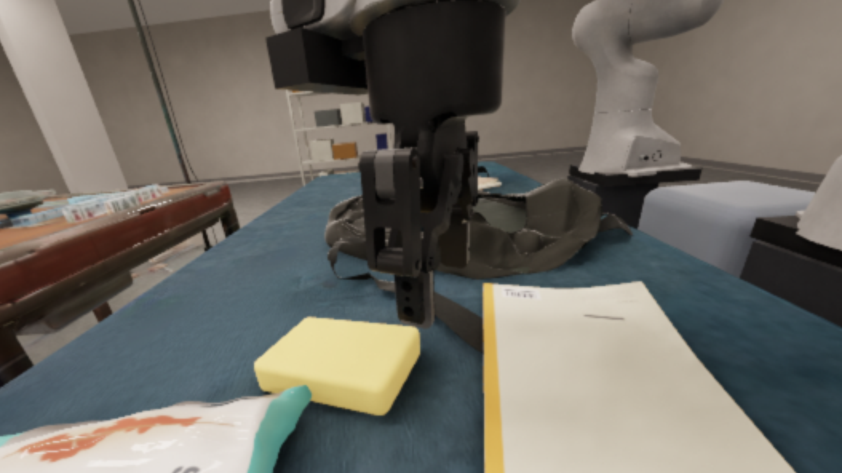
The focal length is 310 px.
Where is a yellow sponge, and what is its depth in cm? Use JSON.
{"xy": [377, 369], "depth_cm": 21.4}
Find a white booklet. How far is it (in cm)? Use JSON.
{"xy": [623, 374], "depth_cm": 21.3}
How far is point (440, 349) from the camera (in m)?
0.265
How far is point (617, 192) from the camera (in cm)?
74.0
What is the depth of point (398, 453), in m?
0.185
